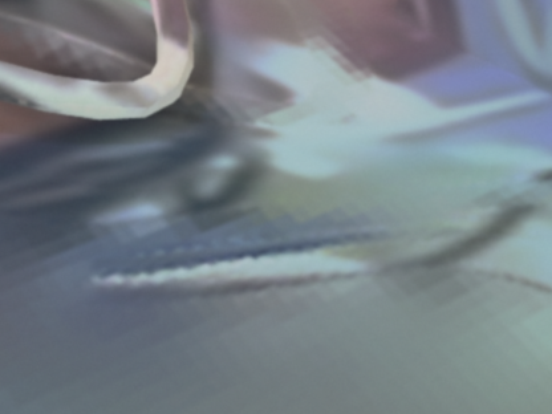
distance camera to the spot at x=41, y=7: 20.1 cm
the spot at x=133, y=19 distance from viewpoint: 20.7 cm
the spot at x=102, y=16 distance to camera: 20.5 cm
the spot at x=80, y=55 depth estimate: 19.7 cm
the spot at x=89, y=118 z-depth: 19.7 cm
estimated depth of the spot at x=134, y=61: 20.2 cm
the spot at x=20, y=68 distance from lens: 18.7 cm
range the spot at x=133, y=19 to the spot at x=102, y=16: 0.6 cm
